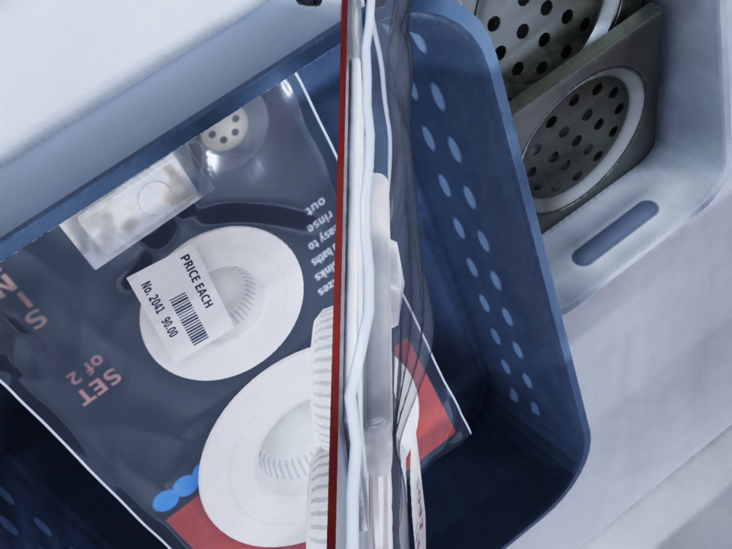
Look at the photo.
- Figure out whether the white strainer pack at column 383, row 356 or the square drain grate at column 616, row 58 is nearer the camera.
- The white strainer pack.
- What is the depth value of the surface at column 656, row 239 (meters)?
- Approximately 0.427 meters.
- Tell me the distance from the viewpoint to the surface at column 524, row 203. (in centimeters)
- Approximately 33.5 centimeters.
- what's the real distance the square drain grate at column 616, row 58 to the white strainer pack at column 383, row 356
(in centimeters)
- Approximately 32.8 centimeters.
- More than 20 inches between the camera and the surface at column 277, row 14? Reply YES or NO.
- NO.
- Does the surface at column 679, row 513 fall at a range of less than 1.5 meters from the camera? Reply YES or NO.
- YES.
